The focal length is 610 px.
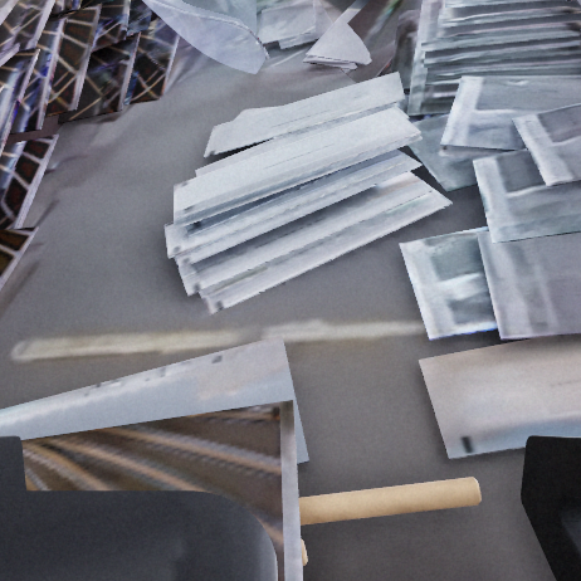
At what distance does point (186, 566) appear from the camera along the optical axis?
0.032m

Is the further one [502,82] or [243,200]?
[502,82]

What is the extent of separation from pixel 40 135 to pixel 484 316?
0.950 ft

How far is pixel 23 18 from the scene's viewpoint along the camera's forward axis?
31.8 centimetres

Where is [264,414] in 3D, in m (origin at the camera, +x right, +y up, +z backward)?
(-0.006, -0.026, -0.127)

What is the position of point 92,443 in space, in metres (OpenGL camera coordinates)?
(-0.044, -0.034, -0.130)

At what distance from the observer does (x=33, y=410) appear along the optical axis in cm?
18.4

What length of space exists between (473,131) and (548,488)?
0.529 feet

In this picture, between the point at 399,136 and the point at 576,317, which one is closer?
the point at 576,317

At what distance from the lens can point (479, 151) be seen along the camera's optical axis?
0.237 meters

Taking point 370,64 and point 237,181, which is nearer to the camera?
point 237,181

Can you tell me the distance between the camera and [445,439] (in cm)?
14.8

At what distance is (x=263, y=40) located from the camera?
0.395m

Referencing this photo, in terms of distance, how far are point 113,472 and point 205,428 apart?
21 mm

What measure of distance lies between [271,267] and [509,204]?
0.269 ft

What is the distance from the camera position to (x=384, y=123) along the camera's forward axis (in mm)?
237

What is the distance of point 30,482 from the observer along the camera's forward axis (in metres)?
0.124
